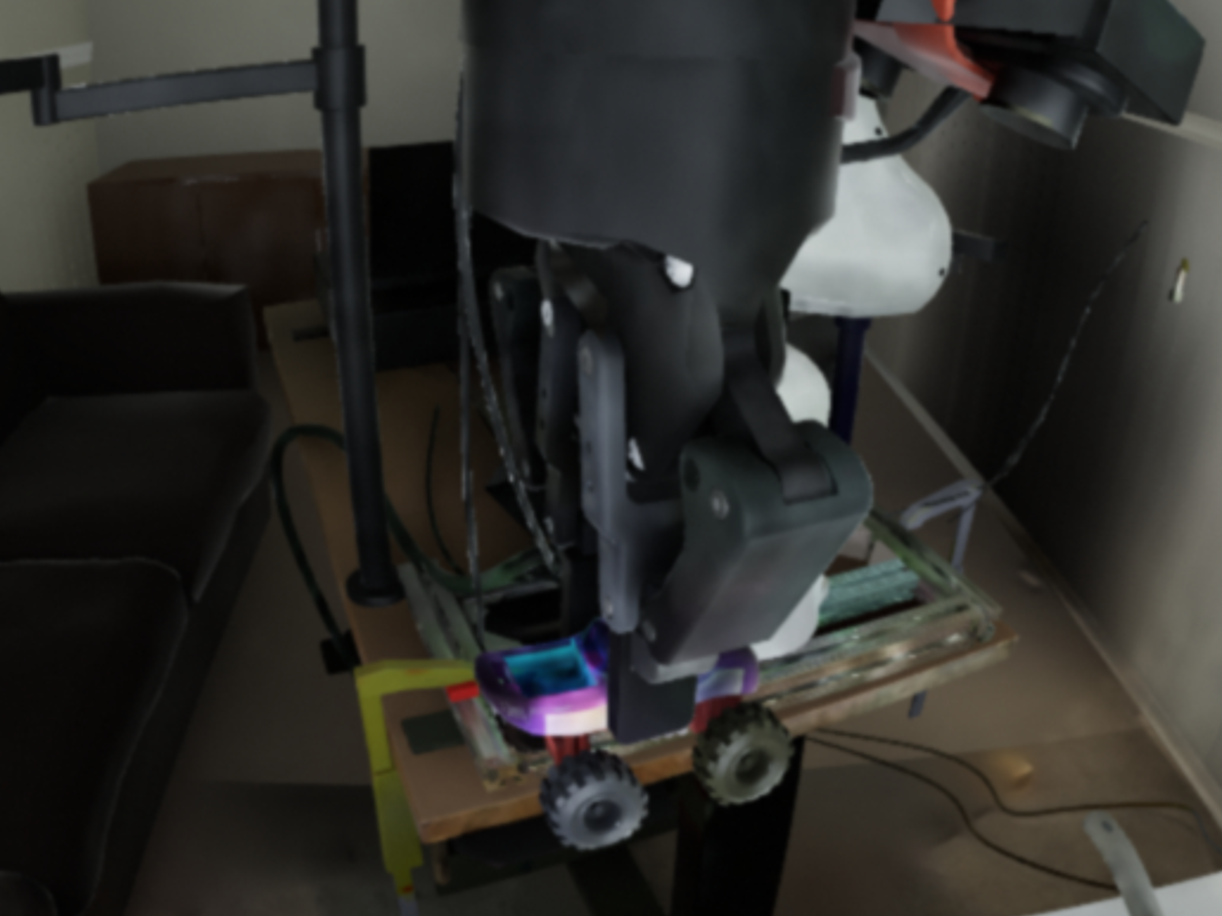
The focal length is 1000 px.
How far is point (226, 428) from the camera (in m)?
2.02
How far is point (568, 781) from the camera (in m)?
0.23
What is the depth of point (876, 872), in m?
1.54
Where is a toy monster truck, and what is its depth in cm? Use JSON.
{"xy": [551, 696], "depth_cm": 23.3}
